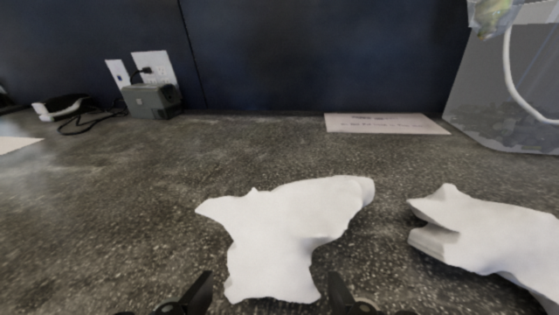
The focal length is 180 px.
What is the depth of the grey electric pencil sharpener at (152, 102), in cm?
57.0
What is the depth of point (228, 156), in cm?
37.6
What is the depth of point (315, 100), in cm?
56.2
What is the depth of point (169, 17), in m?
0.514
